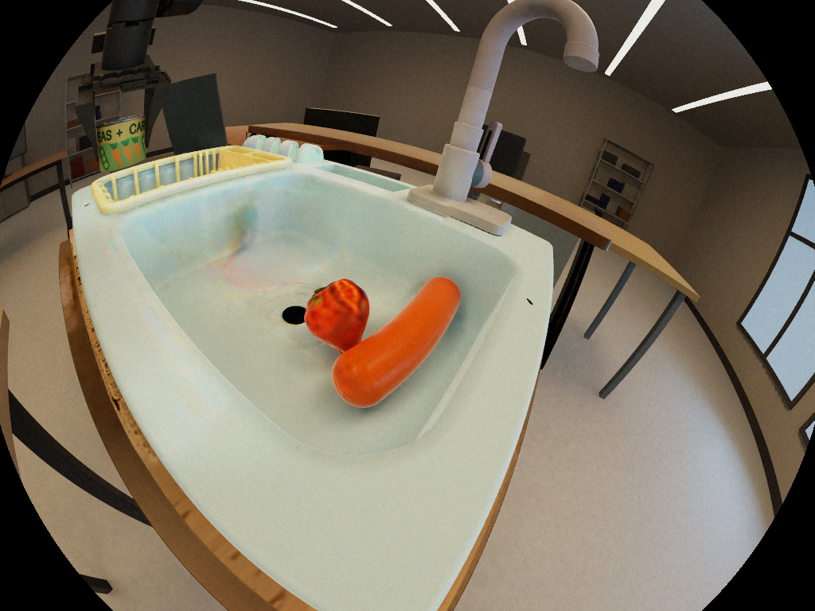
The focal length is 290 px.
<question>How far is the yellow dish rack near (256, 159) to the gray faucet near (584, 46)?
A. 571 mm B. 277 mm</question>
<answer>B.</answer>
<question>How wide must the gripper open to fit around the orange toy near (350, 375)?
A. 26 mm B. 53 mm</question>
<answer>A.</answer>
